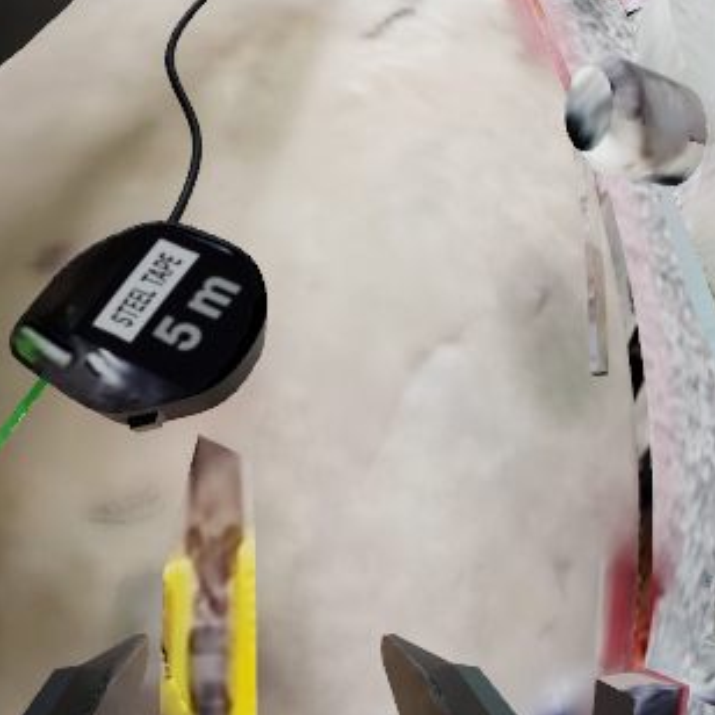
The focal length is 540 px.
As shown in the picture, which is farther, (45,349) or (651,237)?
(651,237)

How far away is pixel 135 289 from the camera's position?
161 millimetres

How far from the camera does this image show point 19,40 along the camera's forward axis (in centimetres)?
16.1

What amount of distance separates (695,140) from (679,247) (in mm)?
100

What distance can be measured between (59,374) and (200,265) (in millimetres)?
57

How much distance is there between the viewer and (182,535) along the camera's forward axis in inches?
6.63

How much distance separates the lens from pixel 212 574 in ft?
0.548

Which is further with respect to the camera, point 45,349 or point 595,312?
point 595,312

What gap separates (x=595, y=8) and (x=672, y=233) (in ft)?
0.552

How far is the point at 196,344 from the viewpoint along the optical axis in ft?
0.527

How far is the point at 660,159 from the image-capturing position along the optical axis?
154 millimetres

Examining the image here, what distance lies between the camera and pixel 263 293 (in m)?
0.170

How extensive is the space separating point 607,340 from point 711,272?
5.8cm

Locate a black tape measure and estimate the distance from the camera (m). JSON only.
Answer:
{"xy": [119, 302], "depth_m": 0.159}

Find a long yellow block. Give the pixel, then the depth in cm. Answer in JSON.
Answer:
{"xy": [217, 616], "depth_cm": 16.4}

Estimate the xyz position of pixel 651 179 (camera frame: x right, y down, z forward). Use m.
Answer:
(0.104, -0.063, 0.167)

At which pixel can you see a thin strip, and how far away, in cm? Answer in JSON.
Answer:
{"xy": [593, 244], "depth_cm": 23.2}

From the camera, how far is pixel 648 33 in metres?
0.199

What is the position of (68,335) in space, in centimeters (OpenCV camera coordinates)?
(-9.0, -0.9, 15.4)

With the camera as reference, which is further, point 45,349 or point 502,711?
point 45,349
